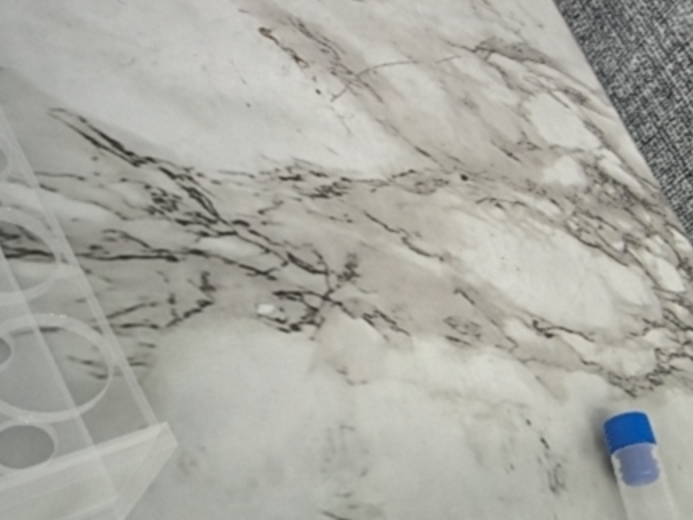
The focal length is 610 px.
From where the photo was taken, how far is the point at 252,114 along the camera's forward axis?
0.655 feet

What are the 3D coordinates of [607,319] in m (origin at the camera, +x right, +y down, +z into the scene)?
(0.105, 0.023, 0.227)

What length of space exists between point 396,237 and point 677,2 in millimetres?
363

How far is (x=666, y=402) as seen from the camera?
0.697 ft

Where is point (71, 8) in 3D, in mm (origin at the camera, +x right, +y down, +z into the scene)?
(-67, -64, 191)

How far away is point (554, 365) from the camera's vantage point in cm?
19.5

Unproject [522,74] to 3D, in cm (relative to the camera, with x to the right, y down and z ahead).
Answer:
(9.7, -9.8, 32.5)

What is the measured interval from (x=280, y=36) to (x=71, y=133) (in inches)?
3.65

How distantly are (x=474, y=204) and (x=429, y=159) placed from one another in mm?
23

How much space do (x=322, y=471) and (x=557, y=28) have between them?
362 mm

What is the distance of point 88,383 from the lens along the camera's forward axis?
129mm

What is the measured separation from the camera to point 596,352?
21.0cm

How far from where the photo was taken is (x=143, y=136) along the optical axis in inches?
6.87

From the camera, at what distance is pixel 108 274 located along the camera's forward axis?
14.6 cm

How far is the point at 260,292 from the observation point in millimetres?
160

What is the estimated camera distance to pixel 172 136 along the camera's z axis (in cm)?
17.9
